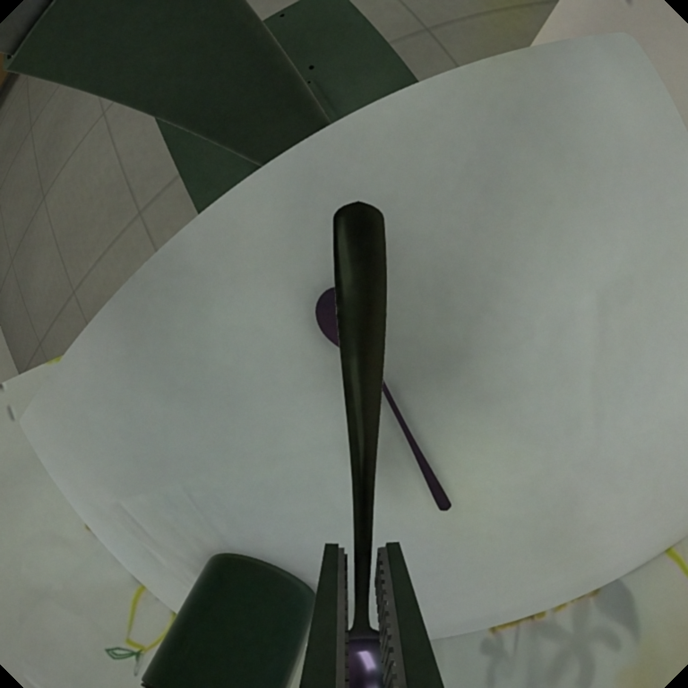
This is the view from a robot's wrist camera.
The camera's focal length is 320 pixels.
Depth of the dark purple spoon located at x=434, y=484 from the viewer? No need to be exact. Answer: 9 in
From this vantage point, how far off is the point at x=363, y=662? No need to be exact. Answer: 4 in
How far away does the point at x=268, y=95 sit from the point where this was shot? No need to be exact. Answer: 12 in
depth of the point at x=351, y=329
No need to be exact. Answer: 3 in
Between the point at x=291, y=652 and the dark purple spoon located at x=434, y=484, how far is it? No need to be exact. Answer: 10 in
